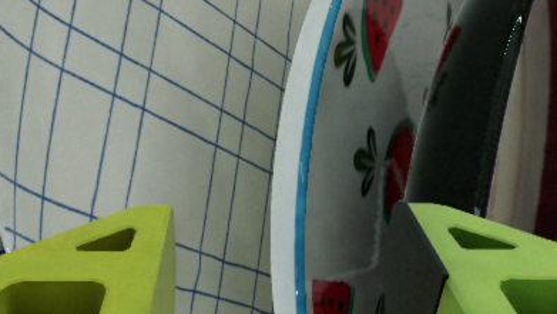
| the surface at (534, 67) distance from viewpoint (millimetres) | 344 |
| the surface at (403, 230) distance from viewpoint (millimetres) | 100 |
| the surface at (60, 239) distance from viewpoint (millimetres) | 90 |
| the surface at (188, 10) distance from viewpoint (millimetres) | 268 |
